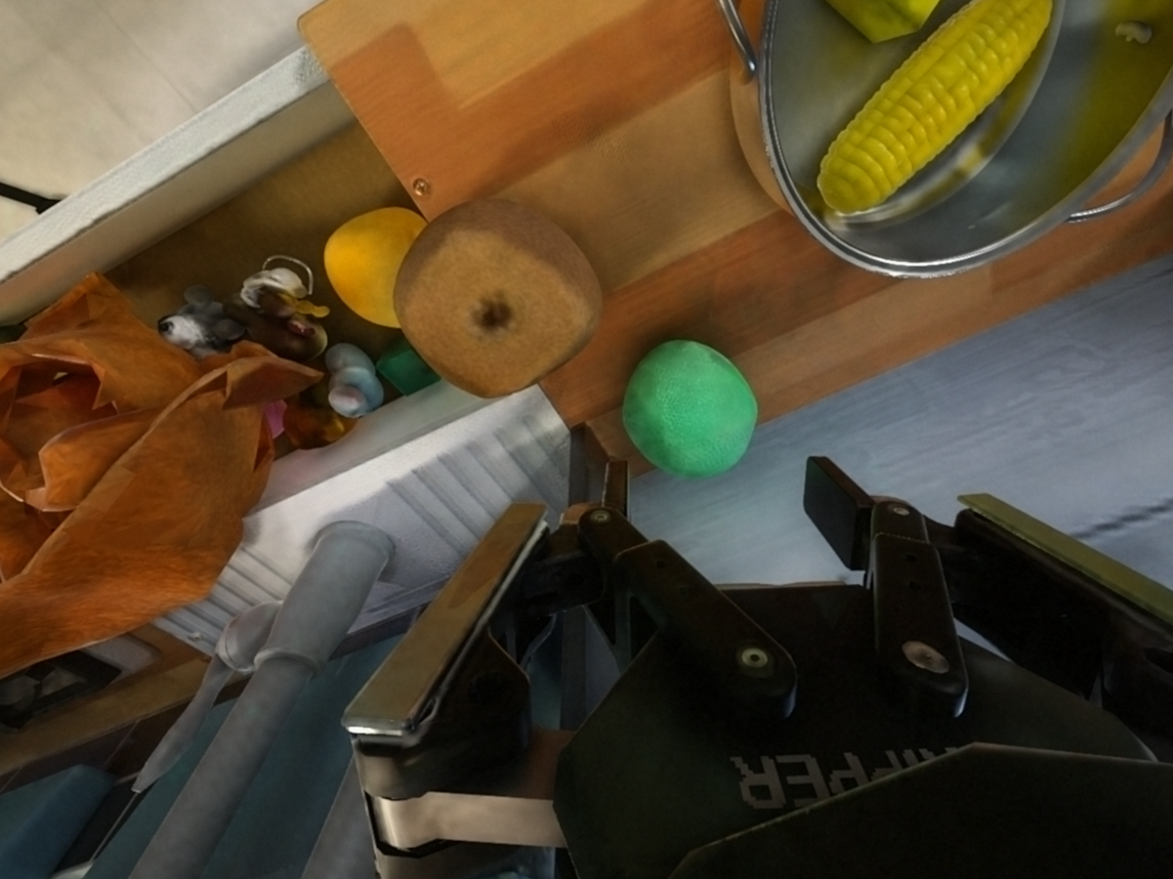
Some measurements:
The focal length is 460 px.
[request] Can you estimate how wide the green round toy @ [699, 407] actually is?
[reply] approximately 62 millimetres
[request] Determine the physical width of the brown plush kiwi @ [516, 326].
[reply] approximately 70 millimetres
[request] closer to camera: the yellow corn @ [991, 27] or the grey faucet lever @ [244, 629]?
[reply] the yellow corn
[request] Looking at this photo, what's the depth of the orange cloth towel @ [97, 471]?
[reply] approximately 217 millimetres
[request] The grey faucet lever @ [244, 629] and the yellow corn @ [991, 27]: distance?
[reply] approximately 420 millimetres
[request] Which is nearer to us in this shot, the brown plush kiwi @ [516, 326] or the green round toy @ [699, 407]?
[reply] the brown plush kiwi
